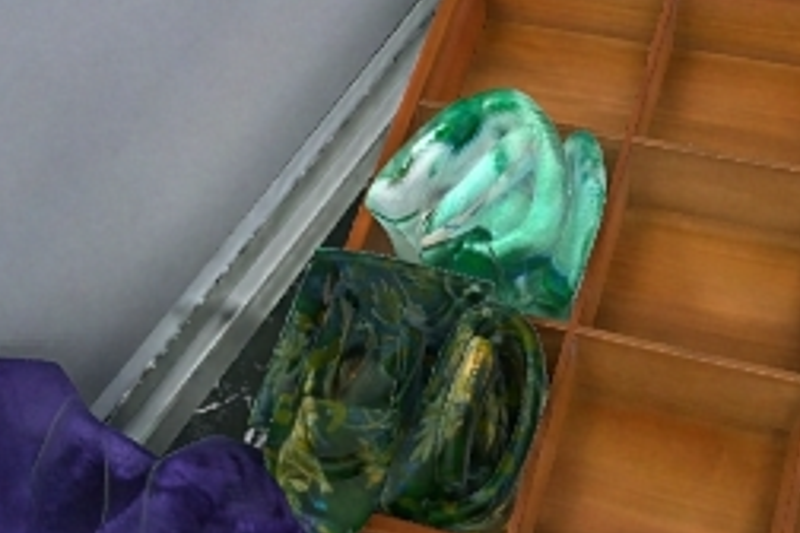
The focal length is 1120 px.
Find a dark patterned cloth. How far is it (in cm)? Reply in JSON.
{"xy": [344, 423], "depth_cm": 36.8}
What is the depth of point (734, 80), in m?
0.480
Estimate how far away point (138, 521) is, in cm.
38.0
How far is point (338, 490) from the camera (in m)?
0.365
